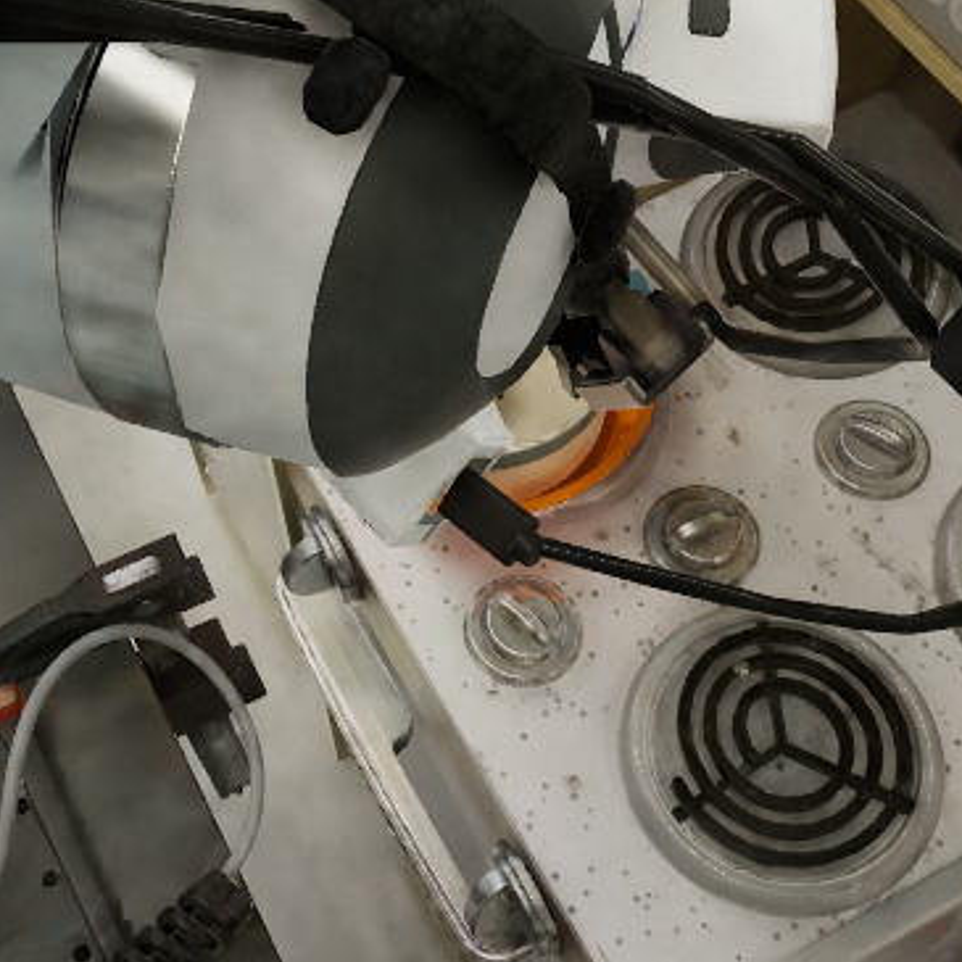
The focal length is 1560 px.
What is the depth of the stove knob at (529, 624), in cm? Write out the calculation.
Real span ≈ 3.6 cm
Edges: (482, 624), (564, 624)
Span in the image = 564 − 482 = 82 px
Depth = focal length × real span ÷ span in the image = 1560 × 3.6 ÷ 82 = 68.5 cm
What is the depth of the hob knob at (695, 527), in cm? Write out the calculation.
Real span ≈ 3.7 cm
Edges: (674, 506), (732, 563)
Span in the image = √((732 − 674)² + (563 − 506)²) = 81 px
Depth = focal length × real span ÷ span in the image = 1560 × 3.7 ÷ 81 = 71.3 cm
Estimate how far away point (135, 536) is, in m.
1.383
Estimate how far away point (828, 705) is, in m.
0.658
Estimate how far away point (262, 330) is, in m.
0.251
